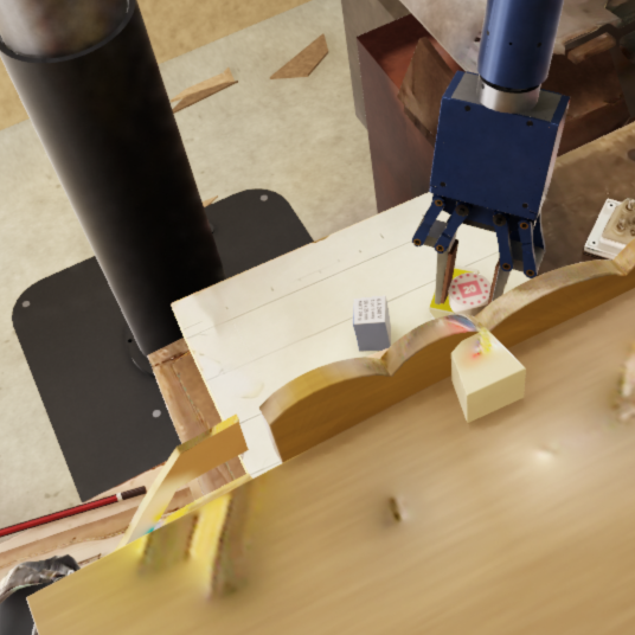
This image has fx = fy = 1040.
Query: camera to the red pencil seen at (82,507) distance pls
Round it. Tell me briefly.
Result: About 38 inches.
Query: camera to the small grey white box seen at (373,314) distance pls
Round it. Tell me briefly.
Result: About 35 inches.
Query: camera to the spot at pixel (97,527) distance pls
Round it. Tell me briefly.
Result: About 37 inches.
Query: camera to the spot at pixel (478,159) distance pls
Round it. Tell me briefly.
Result: About 29 inches.
Query: camera to the spot at pixel (525,149) distance pls
Round it. Tell me briefly.
Result: About 28 inches.
